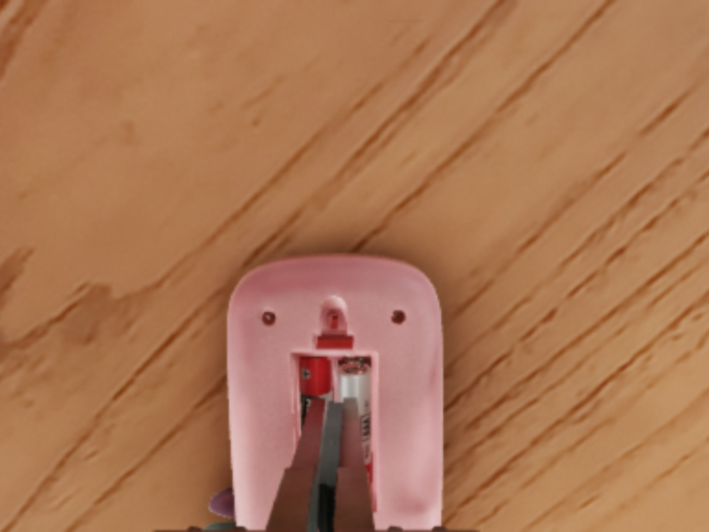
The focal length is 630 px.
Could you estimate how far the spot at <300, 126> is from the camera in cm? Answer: 19
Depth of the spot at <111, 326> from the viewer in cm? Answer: 21
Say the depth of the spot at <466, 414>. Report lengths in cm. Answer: 22
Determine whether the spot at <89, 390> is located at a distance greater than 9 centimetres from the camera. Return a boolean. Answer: true
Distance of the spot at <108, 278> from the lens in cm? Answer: 20
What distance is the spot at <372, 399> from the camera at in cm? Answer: 20
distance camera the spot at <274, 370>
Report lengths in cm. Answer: 19
